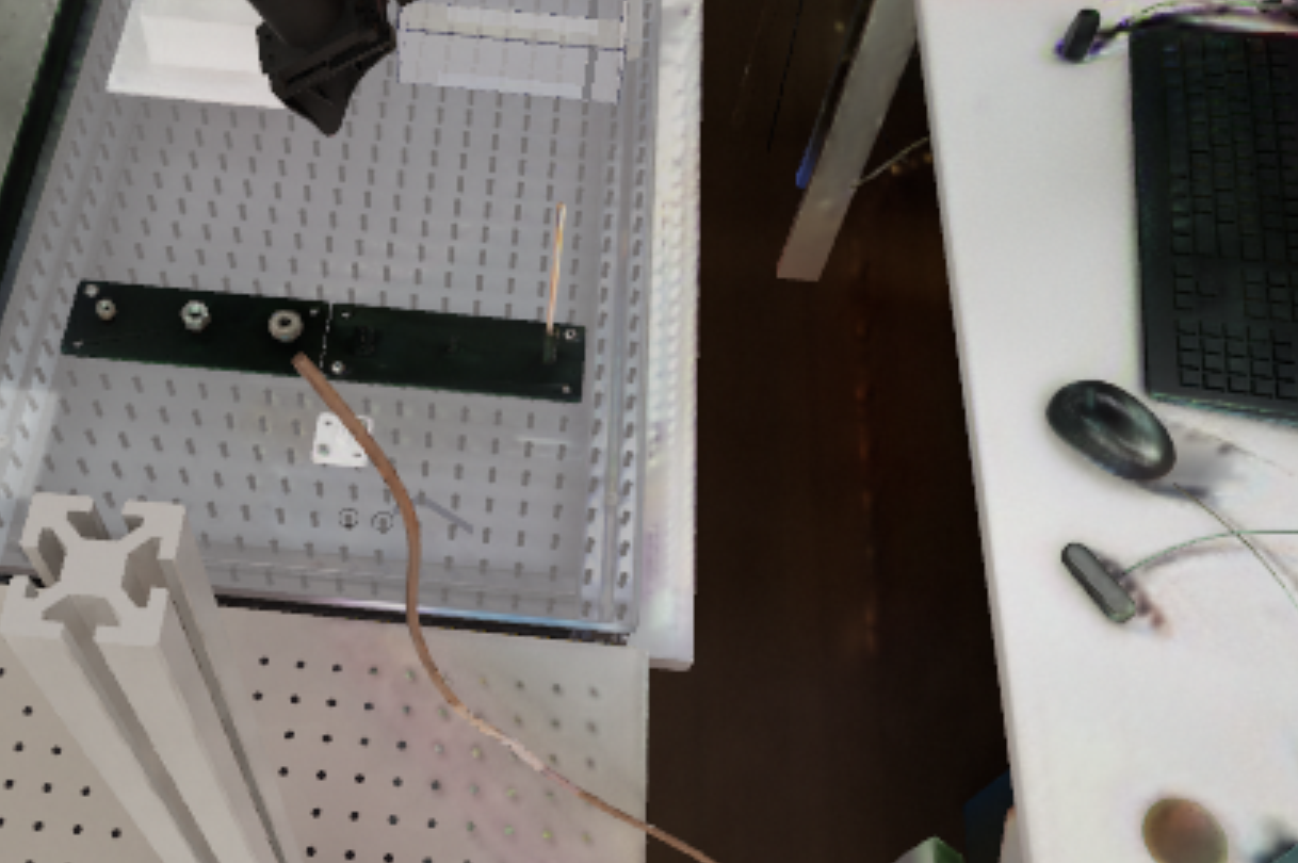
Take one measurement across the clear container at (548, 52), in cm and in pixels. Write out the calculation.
Real span ≈ 21.6 cm
Endpoints: (396, 13), (642, 36)
Span in the image = √((642 − 396)² + (36 − 13)²) = 247 px
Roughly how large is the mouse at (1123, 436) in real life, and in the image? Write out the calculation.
Real span ≈ 10.6 cm
Endpoints: (1055, 391), (1172, 469)
Span in the image = √((1172 − 1055)² + (469 − 391)²) = 141 px
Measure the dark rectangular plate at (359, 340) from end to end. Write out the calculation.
Real span ≈ 20.0 cm
Endpoints: (326, 340), (585, 364)
Span in the image = √((585 − 326)² + (364 − 340)²) = 260 px
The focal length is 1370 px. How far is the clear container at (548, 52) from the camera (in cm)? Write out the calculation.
Distance from the camera = focal length × real span ÷ span in the image = 1370 × 21.6 ÷ 247 = 119.8 cm
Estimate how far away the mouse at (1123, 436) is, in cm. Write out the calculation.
Distance from the camera = focal length × real span ÷ span in the image = 1370 × 10.6 ÷ 141 = 103.0 cm
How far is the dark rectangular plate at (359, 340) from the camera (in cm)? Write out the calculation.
Distance from the camera = focal length × real span ÷ span in the image = 1370 × 20.0 ÷ 260 = 105.4 cm
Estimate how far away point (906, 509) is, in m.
1.875
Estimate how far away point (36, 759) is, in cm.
89.4
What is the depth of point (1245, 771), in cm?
97.5
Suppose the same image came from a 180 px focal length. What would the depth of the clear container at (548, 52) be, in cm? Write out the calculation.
Distance from the camera = focal length × real span ÷ span in the image = 180 × 21.6 ÷ 247 = 15.7 cm
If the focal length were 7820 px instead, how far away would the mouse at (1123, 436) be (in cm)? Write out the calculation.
Distance from the camera = focal length × real span ÷ span in the image = 7820 × 10.6 ÷ 141 = 587.9 cm
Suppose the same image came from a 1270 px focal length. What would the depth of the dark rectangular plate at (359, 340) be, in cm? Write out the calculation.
Distance from the camera = focal length × real span ÷ span in the image = 1270 × 20.0 ÷ 260 = 97.7 cm
